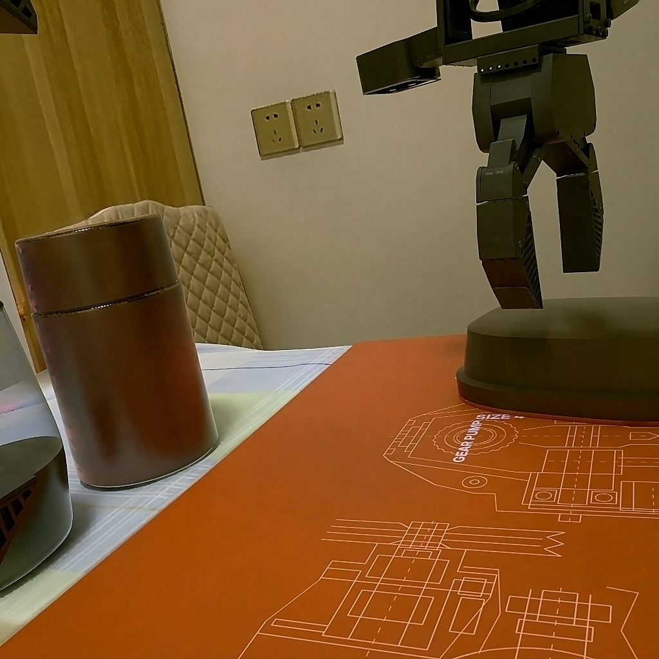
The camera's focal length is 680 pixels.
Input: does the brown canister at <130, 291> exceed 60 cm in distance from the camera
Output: no
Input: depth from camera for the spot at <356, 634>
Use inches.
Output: 11.2 in
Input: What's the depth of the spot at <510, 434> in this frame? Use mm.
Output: 446 mm
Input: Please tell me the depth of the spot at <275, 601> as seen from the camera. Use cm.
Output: 31.6 cm
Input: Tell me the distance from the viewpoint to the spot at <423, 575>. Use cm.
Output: 31.5 cm
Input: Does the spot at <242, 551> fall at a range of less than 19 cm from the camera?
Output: no
